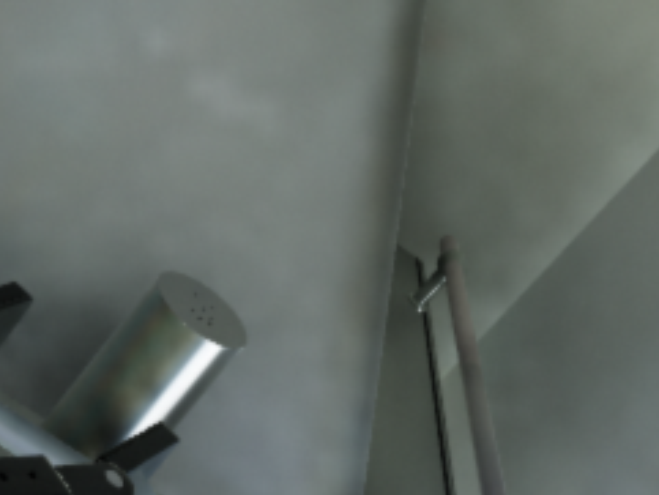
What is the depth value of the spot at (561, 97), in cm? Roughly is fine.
Depth: 84 centimeters.
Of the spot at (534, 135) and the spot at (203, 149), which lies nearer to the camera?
The spot at (203, 149), it seems.
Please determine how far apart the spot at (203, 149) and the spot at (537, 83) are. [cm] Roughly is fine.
Approximately 40 centimeters.
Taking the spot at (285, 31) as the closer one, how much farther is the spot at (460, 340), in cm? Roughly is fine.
It's 22 centimeters deeper.
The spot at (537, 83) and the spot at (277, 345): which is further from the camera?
The spot at (537, 83), I'd say.
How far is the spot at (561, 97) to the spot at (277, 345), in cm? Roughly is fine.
I get 40 centimeters.
